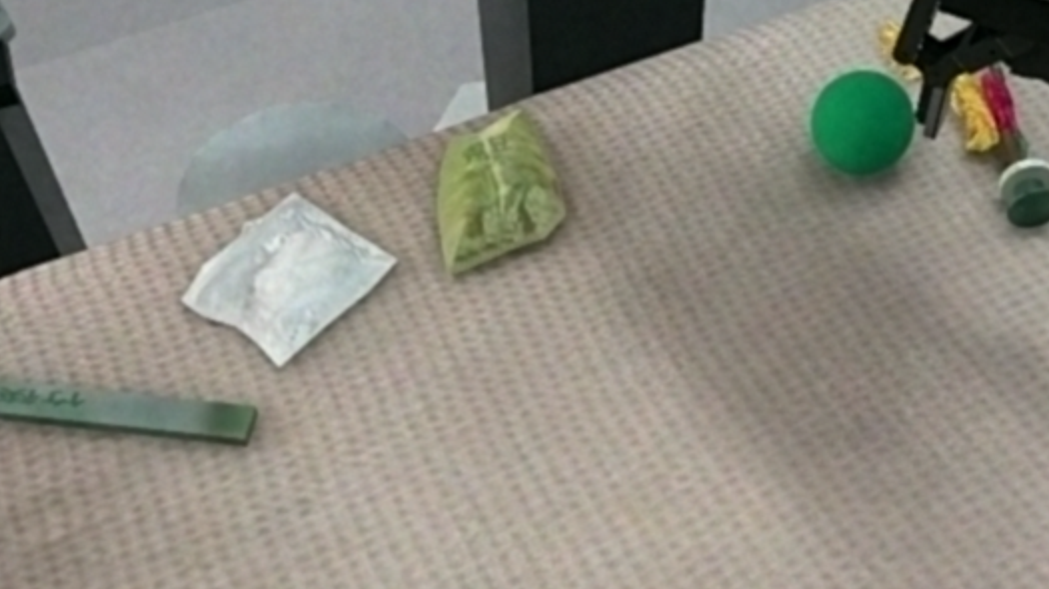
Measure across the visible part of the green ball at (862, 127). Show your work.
True size ≈ 6.3 cm
Endpoints: (862, 70), (862, 175)
Size in pixels = 175 − 70 = 105 px
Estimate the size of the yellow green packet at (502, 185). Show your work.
True size ≈ 7.7 cm
Endpoints: (437, 212), (551, 166)
Size in pixels = √((551 − 437)² + (212 − 166)²) = 123 px
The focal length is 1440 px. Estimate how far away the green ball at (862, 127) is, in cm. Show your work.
Distance from the camera = focal length × true size ÷ size in pixels = 1440 × 6.3 ÷ 105 = 86.4 cm
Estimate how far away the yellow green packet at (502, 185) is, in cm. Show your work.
Distance from the camera = focal length × true size ÷ size in pixels = 1440 × 7.7 ÷ 123 = 90.1 cm
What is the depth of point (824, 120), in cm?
87.0
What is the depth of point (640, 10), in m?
1.071
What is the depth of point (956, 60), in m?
0.712
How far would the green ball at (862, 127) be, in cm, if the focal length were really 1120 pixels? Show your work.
Distance from the camera = focal length × true size ÷ size in pixels = 1120 × 6.3 ÷ 105 = 67.2 cm
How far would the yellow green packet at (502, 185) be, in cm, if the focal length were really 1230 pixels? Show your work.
Distance from the camera = focal length × true size ÷ size in pixels = 1230 × 7.7 ÷ 123 = 77.0 cm
